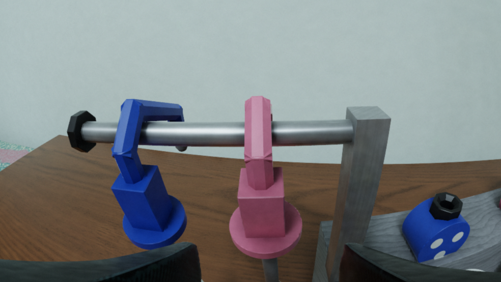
wrist-cam fingertip alignment to point x=143, y=127: Left 51 millimetres; up 36 millimetres
tool tip to point x=301, y=257: 208 millimetres
approach-axis distance from the jaw tips to point x=290, y=218: 40 millimetres
gripper advance needed to reach point x=143, y=127: 31 millimetres
point x=290, y=218 offset from gripper (L/R): Right 8 millimetres
